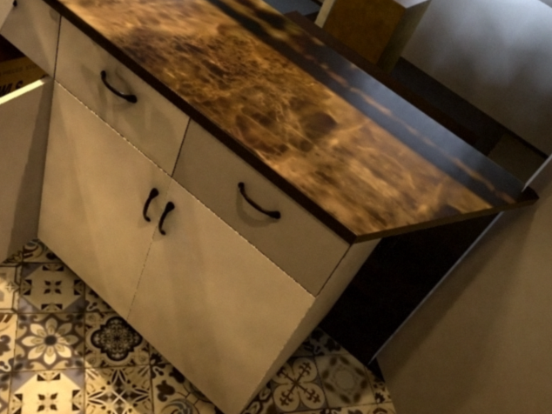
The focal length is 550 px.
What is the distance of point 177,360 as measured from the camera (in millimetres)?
1768

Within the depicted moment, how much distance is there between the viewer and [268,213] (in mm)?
1239

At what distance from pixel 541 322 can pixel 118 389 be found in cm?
127.4

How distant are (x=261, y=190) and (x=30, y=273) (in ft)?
3.608

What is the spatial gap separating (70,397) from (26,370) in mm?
160

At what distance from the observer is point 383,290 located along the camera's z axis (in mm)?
2472

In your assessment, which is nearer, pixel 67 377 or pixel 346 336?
pixel 67 377

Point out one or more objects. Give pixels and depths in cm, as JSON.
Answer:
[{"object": "white cabinet door", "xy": [114, 239], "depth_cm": 167.9}]

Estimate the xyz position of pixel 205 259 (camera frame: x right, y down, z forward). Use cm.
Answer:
(-18.6, 13.8, 147.1)

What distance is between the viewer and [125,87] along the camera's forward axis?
53.55 inches

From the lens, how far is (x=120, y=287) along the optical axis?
1776 millimetres

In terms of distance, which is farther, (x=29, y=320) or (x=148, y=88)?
(x=29, y=320)

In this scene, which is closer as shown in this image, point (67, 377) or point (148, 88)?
point (148, 88)

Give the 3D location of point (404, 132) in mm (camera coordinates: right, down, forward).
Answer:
(356, -206, 1507)

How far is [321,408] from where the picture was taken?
1.964 metres

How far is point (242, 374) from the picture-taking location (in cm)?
159.7

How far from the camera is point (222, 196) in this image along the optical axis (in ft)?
4.363

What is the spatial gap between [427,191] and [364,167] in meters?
0.173
